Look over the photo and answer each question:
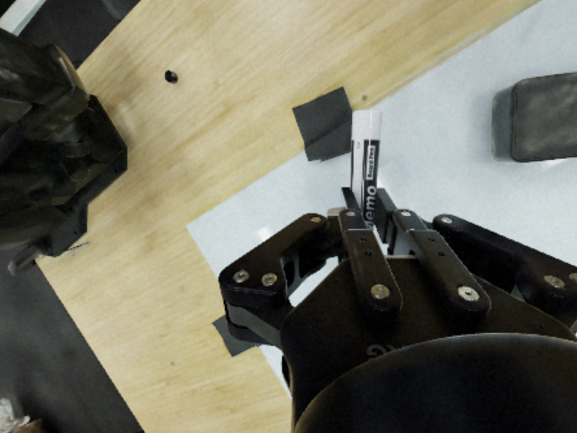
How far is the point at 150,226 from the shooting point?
0.995 feet

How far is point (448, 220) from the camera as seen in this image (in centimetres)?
11.1

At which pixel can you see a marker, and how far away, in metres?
(365,189), 0.148 metres

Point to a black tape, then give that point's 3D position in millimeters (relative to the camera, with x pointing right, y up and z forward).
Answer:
(316, 126), at (28, 80, 209)

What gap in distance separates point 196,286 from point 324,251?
222mm

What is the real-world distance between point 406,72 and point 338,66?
2.12 inches

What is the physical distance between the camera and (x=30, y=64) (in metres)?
0.177

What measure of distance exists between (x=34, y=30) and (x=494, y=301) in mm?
1964

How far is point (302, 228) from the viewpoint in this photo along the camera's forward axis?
0.370 feet

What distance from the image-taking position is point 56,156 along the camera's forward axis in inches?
10.75

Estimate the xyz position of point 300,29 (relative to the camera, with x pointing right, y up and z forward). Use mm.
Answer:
(13, 157, 195)

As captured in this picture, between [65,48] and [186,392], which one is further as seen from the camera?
[65,48]

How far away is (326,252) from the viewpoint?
0.124 metres

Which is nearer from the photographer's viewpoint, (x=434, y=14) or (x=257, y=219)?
(x=434, y=14)

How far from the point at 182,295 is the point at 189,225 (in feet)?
0.299

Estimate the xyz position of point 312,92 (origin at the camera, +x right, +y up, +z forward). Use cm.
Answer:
(2.4, 10.8, 20.5)

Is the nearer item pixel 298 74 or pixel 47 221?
pixel 298 74

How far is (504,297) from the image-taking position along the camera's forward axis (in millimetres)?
73

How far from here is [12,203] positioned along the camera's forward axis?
0.885 ft
